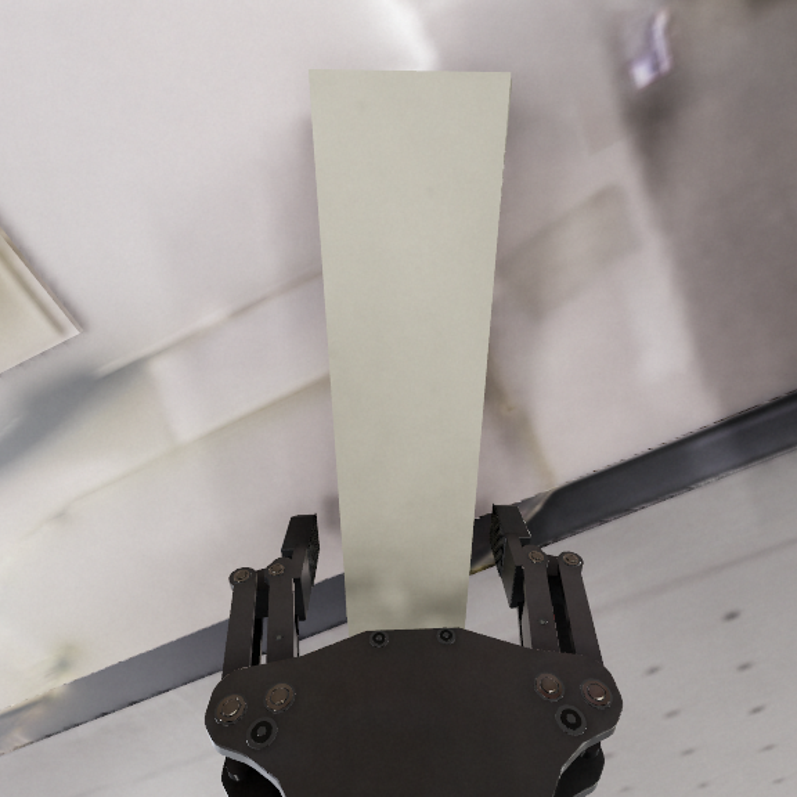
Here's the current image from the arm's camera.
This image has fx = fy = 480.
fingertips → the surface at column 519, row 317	3.2 inches
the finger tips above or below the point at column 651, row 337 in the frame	below
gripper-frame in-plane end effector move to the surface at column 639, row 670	right by 4.4 inches and down by 3.9 inches
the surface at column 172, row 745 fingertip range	7.1 inches
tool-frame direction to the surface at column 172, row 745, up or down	down
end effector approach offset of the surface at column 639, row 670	0.3 inches
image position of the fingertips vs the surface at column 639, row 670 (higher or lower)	higher
